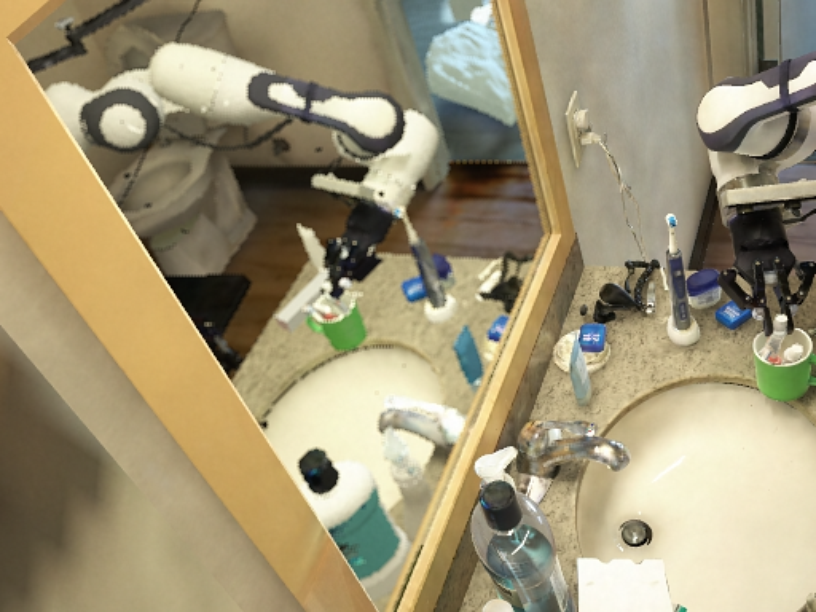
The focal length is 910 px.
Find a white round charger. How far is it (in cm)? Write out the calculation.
Position in the image: (676, 335)
Opposite edges: (668, 331), (699, 331)
Apparent span = 699 - 668 = 31 px
Physical span ≈ 4.7 cm
Depth = focal length * physical span / apparent span = 910 * 4.7 / 31 = 138.0 cm
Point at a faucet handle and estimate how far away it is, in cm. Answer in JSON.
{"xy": [534, 442], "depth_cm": 126.6}
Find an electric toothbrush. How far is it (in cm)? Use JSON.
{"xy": [674, 268], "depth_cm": 133.4}
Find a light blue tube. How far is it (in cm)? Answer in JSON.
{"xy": [574, 364], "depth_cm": 132.9}
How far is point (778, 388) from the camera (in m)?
1.277
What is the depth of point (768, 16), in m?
2.615
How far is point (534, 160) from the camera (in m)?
1.383
